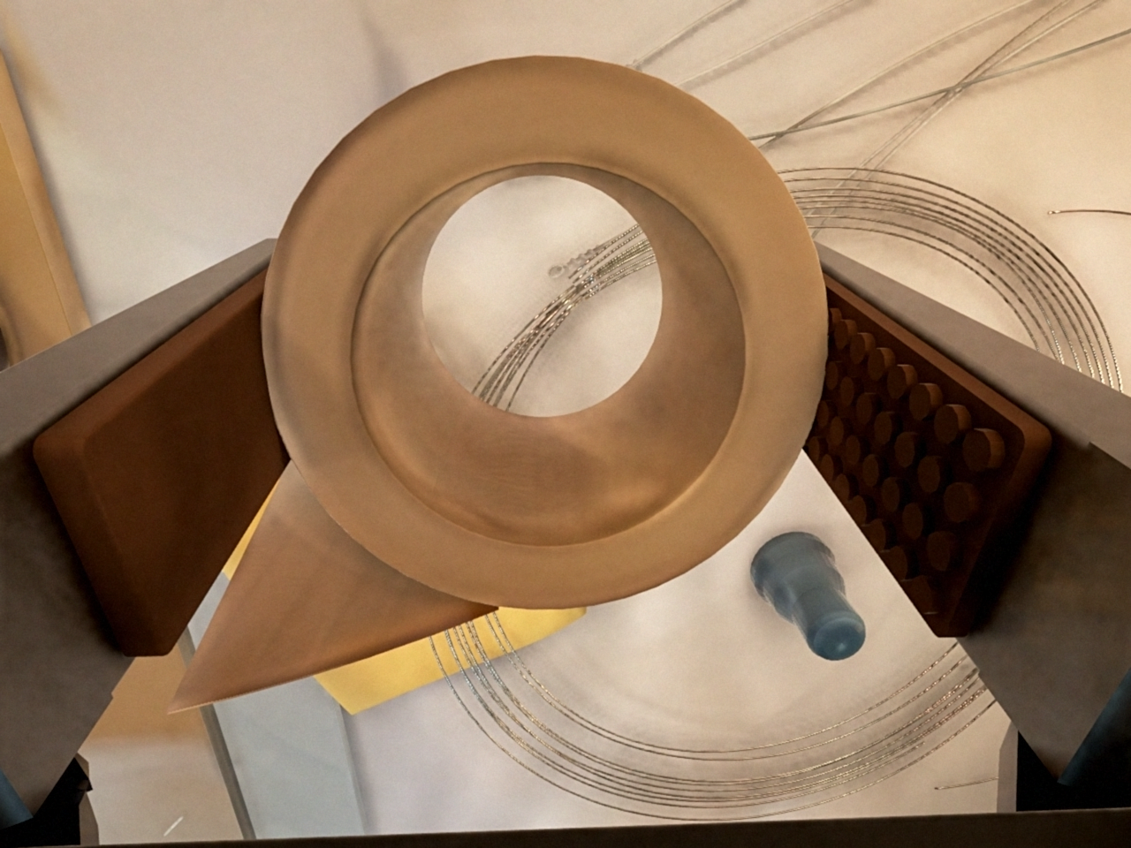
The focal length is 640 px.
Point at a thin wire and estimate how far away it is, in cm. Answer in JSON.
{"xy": [902, 102], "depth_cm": 15.5}
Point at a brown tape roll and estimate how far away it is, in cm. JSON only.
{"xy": [710, 400], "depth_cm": 8.3}
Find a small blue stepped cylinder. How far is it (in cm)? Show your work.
Position in the image: (800, 551)
Endpoints: (760, 596), (833, 553)
Span in the image = √((833 - 760)² + (596 - 553)²) = 85 px
True span ≈ 2.6 cm
Distance from the camera = focal length · true span / span in the image = 640 · 2.6 / 85 = 19.6 cm
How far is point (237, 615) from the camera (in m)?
0.094
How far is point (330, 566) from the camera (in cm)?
9.9
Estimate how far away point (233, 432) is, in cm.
6.2
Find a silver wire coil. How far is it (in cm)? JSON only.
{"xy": [851, 772], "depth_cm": 23.3}
